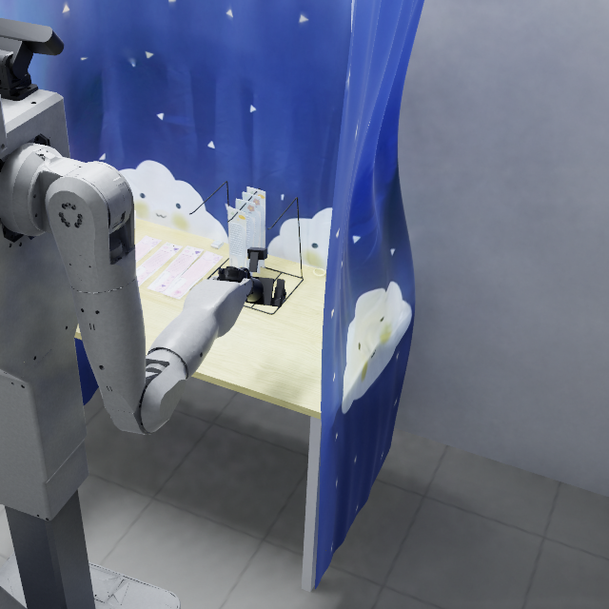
> How far from the camera would you say the pink comb at [202, 270] is?
Around 274 cm.
> How far from the camera would you say point [146, 377] is?
About 170 cm from the camera.
> What's the distance from my viewpoint to point [37, 499]?
Approximately 191 cm.
> Of point [110, 300] and point [6, 426], which is a longer way from the camera?
Point [6, 426] is the farther one.
> Checking: how far is point [30, 228] from my camera right now?
Its depth is about 152 cm.
> Where along the depth axis is point [268, 285], counting from the camera?
Roughly 218 cm from the viewpoint.
> Looking at this photo, what's the depth of point [108, 323]?
156 cm from the camera.
